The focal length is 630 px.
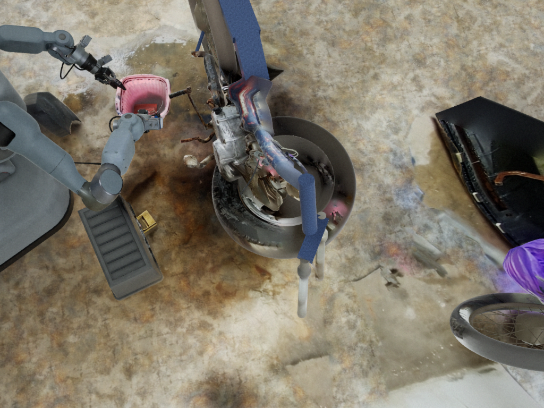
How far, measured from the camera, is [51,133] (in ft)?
8.76

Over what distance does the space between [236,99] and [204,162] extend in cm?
31.8

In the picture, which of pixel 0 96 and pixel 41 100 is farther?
pixel 41 100

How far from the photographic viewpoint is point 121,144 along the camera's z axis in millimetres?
2134

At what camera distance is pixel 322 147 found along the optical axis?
2.51 meters

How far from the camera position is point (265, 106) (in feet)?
7.32

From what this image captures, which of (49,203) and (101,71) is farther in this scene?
(101,71)

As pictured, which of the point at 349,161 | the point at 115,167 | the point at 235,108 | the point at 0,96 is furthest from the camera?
the point at 349,161

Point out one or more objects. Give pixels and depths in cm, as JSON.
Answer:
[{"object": "kick start lever", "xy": [175, 94], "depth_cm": 232.7}, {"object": "dark gray box", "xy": [120, 235], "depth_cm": 235.5}, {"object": "motorcycle assembly", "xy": [230, 125], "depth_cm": 229.3}]

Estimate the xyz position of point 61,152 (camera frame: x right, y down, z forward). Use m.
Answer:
(-0.643, -0.158, 1.937)

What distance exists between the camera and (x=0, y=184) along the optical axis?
2315 millimetres

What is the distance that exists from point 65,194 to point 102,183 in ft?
1.76

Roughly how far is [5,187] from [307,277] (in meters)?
1.16

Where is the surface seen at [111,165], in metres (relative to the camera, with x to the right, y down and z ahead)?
(-0.525, -0.126, 2.077)

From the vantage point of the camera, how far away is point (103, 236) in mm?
2356

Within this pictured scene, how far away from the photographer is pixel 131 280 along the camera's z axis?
232.9cm

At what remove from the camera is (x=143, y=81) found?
103.42 inches

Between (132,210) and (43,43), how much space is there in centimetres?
72.0
